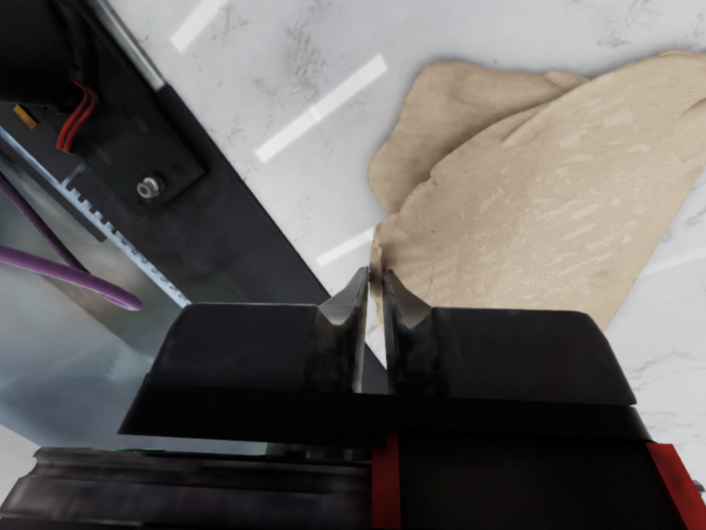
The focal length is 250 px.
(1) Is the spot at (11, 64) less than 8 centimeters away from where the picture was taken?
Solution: nope
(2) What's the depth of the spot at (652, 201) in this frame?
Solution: 14.2 centimeters
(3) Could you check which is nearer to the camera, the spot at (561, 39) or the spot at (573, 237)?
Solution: the spot at (561, 39)
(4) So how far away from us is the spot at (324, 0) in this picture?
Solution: 13.2 centimeters
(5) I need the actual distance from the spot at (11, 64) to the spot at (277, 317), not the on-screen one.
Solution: 19.8 centimeters
